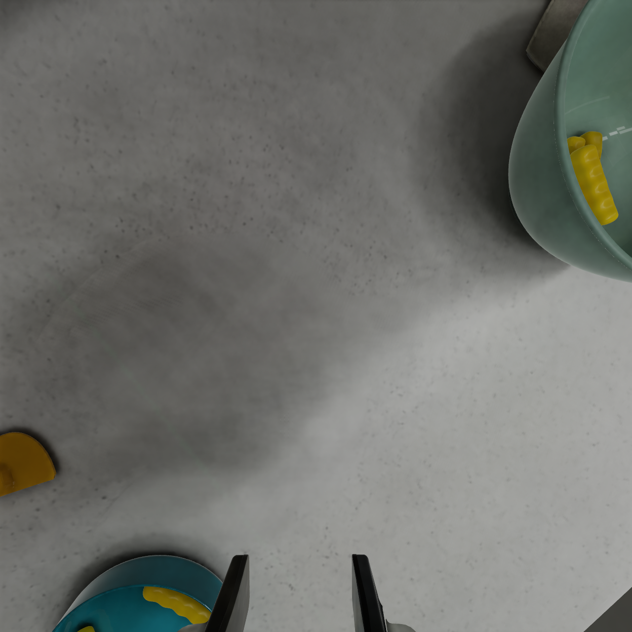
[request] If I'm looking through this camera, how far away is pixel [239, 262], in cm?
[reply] 20.7 centimetres
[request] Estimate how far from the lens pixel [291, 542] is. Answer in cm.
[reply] 21.3 centimetres
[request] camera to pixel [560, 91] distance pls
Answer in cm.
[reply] 13.4 centimetres
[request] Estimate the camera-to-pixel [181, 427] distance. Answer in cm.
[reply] 20.5 centimetres
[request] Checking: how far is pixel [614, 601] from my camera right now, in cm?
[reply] 23.8 centimetres
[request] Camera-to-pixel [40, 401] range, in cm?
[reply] 19.6 centimetres
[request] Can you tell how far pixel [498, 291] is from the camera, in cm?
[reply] 22.5 centimetres
